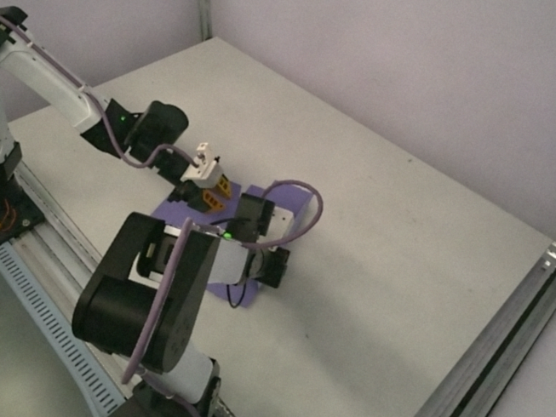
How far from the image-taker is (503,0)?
0.85m

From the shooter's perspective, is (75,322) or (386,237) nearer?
(75,322)

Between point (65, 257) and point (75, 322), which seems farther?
point (65, 257)

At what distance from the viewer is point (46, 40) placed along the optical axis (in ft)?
3.90

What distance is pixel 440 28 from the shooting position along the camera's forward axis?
96.9 cm

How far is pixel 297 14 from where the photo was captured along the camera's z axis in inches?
48.28

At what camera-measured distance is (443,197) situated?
108.7cm

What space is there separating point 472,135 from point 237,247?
26.75 inches

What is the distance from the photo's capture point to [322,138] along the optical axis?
1206mm

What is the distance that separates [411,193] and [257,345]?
0.49 m

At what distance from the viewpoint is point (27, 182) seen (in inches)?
42.59

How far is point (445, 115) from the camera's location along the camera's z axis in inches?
42.37

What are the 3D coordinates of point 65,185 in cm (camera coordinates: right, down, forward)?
(-47.1, -5.3, 106.7)

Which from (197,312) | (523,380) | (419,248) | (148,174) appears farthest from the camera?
(148,174)

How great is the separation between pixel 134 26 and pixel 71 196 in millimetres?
581

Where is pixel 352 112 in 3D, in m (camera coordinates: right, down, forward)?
(0.197, -0.257, 1.281)

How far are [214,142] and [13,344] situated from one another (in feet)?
1.96

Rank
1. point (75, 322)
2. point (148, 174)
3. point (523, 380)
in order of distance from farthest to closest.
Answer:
point (148, 174) → point (523, 380) → point (75, 322)

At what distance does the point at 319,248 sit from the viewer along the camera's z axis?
98.2 cm

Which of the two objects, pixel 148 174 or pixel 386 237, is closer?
pixel 386 237

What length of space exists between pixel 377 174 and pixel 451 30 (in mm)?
350

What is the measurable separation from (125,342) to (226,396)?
1.361ft

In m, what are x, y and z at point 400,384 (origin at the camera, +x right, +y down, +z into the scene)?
(0.197, 0.280, 0.811)
